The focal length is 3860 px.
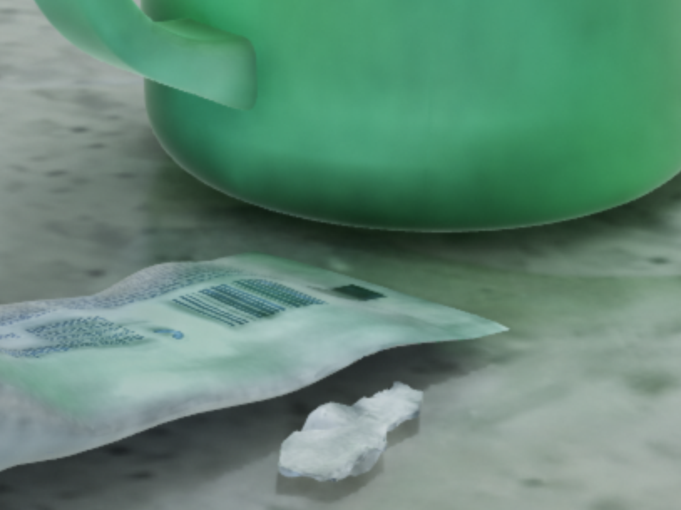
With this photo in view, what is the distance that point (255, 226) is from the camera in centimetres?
45.9

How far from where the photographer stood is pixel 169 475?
15.41 inches

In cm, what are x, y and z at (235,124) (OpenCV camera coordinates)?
(-1.2, -1.5, 45.4)

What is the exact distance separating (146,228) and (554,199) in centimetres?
4.9

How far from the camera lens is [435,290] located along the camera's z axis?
17.33 inches

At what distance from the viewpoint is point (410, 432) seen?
15.85 inches

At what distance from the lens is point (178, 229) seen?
0.46 metres

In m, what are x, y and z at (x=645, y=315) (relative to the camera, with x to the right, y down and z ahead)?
(0.034, 0.007, 0.434)

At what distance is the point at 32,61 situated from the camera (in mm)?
516

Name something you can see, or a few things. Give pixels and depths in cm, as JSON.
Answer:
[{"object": "small white scrap", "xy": [312, 452], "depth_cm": 39.1}]

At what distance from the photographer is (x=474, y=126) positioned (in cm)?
44.5

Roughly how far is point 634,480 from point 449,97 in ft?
0.22

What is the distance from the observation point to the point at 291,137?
1.475 ft
